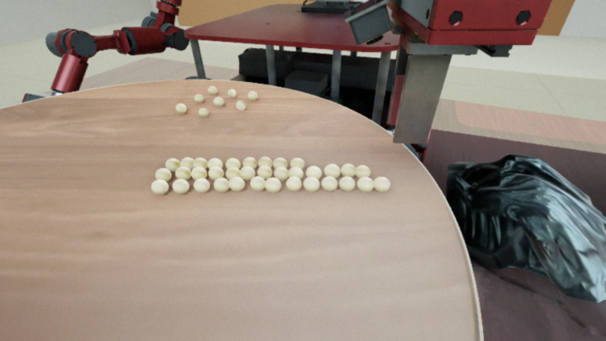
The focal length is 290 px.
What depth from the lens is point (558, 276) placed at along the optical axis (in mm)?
463

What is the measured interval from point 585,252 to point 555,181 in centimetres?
14.3

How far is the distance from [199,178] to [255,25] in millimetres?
639

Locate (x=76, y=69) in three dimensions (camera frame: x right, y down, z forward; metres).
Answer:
(-0.503, -0.224, 0.647)

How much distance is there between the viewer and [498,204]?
1.671ft

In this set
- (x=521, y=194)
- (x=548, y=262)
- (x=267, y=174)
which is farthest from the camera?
(x=521, y=194)

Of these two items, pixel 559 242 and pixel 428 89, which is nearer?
pixel 428 89

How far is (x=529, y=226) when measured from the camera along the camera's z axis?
0.46 metres

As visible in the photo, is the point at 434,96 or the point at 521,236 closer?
the point at 434,96

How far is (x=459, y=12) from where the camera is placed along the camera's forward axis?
0.12m

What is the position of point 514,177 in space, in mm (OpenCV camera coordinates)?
(390, 12, 537)

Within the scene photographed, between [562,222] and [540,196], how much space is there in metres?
0.05

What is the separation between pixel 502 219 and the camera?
0.50 m

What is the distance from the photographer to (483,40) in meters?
0.12

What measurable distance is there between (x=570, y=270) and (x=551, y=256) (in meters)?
0.04

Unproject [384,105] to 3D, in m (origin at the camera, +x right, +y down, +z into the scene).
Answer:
(0.218, -0.174, 0.777)

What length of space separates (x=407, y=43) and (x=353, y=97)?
0.68m

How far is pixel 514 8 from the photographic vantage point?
0.11 m

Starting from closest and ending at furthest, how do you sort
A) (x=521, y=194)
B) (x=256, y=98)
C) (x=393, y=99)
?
1. (x=393, y=99)
2. (x=256, y=98)
3. (x=521, y=194)

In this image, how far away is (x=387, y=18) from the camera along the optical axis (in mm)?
179

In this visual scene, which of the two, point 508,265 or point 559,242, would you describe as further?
point 508,265

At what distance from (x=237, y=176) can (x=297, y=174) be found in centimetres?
5.5

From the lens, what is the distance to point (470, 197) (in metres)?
0.56
